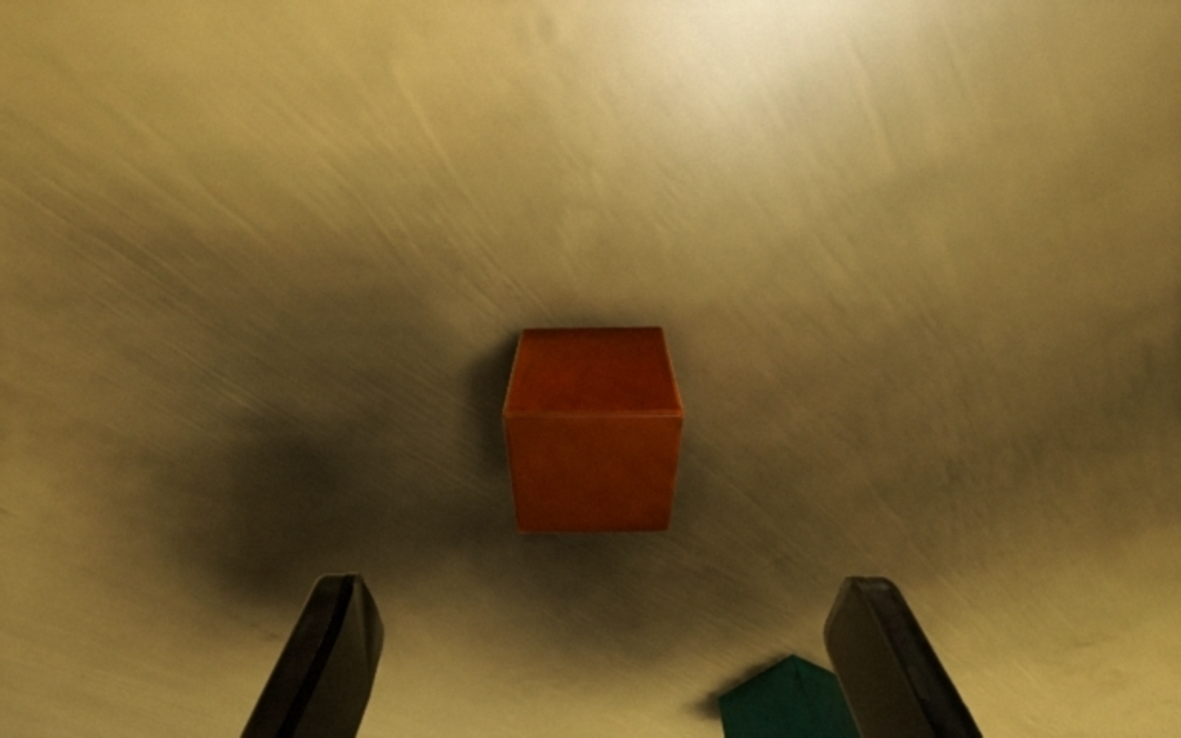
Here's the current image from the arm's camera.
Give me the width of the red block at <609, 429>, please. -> 0.039 metres
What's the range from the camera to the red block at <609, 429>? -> 0.113 metres
